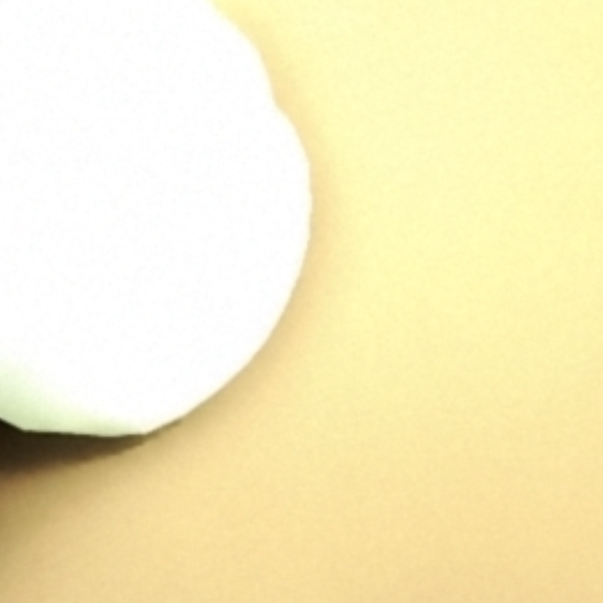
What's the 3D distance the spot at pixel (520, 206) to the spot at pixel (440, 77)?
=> about 21 mm
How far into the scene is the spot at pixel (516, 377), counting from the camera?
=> about 275 mm
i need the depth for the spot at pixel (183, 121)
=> about 251 mm
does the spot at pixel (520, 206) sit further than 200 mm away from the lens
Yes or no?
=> yes
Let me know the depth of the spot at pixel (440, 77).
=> about 285 mm
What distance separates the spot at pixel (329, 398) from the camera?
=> about 273 mm
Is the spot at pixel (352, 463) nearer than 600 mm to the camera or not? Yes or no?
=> yes
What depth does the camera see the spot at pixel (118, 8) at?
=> about 250 mm
